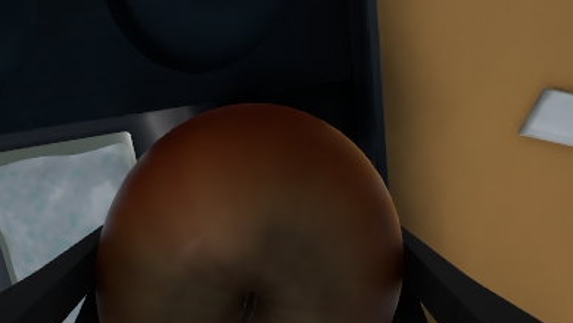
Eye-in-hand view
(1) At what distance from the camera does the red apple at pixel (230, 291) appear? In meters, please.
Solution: I'd say 0.076 m.
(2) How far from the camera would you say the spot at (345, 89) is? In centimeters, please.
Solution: Roughly 14.9 cm.
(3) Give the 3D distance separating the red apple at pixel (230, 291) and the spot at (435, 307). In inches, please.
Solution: 1.7 in or so.
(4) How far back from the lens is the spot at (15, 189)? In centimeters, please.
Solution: About 14.1 cm from the camera.
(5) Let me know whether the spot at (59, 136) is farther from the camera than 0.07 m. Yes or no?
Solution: yes
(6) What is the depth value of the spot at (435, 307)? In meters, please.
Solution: 0.081 m or so.
